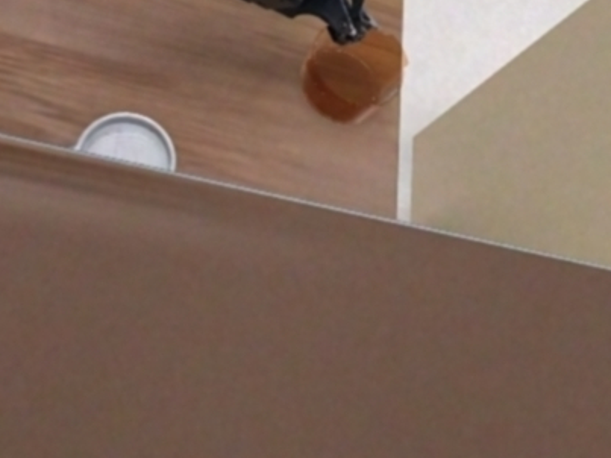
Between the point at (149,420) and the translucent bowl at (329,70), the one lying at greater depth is the translucent bowl at (329,70).
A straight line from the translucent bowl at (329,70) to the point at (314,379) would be 0.296 m long.
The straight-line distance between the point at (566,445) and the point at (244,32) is 0.393 m.
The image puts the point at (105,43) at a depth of 0.419 m.
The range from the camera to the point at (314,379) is 0.299 m.
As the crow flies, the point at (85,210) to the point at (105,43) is 0.206 m.
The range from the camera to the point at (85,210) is 0.278 m.
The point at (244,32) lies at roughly 0.469 m from the camera.
